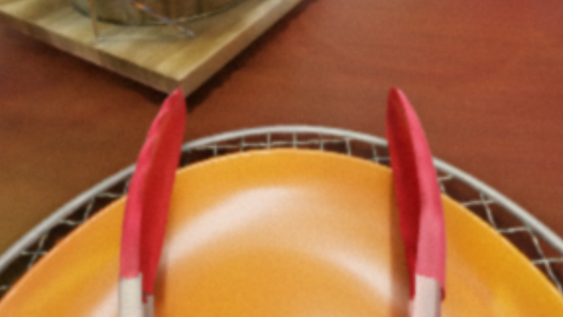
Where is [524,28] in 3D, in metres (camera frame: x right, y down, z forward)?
(0.210, -0.115, 0.310)

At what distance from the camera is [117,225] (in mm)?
165

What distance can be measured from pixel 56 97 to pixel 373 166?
21.3 cm

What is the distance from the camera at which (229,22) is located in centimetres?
26.2

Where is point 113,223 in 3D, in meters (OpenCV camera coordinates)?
(-0.070, 0.024, 0.165)

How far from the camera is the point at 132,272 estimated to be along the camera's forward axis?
0.121 meters

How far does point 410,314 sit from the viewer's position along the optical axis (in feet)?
0.422

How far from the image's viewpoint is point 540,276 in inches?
5.64

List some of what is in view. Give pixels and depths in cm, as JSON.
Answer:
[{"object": "wooden board", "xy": [187, 62], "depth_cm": 22.9}]

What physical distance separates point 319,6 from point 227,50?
5.31 inches

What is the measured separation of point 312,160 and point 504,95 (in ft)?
0.522

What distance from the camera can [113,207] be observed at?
16.6 cm

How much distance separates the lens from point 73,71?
10.62 inches

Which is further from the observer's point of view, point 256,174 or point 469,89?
point 469,89

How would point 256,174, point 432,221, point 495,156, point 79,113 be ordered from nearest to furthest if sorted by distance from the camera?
1. point 432,221
2. point 256,174
3. point 495,156
4. point 79,113

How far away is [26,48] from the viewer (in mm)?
290

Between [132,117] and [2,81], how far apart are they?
11.0 cm

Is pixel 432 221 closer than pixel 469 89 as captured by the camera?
Yes
